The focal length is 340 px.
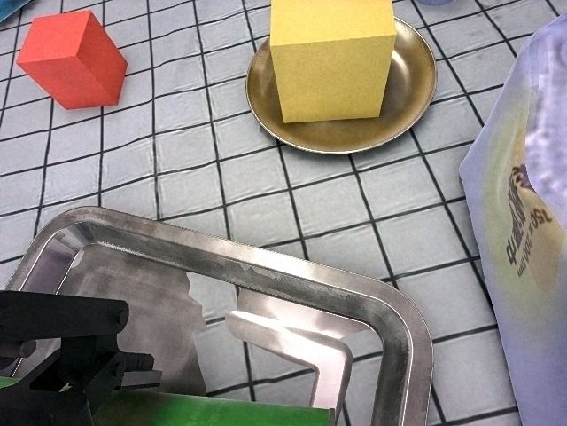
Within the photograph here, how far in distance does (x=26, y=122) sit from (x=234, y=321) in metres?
0.257

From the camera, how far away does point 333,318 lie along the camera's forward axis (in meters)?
0.196

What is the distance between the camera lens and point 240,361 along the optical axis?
0.631ft

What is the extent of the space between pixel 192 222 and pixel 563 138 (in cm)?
20.0

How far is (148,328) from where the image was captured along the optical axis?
0.208m

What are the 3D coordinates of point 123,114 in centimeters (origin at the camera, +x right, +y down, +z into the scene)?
(-13.4, -8.3, 28.4)

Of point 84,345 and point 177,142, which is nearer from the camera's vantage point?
point 84,345

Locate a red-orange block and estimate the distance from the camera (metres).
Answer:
(59, 67), 0.251 metres

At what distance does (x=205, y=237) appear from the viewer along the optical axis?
0.685 ft

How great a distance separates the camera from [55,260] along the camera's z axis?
22.6 cm

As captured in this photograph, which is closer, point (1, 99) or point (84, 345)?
point (84, 345)

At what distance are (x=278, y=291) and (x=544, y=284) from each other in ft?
0.419

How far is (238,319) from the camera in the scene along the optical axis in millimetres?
203

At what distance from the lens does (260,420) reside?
13.6 cm

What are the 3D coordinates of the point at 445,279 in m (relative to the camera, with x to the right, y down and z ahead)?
(0.094, 0.038, 0.197)

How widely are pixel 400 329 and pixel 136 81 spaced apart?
0.286 meters

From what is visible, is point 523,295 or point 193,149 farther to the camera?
point 193,149

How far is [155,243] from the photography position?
0.215m
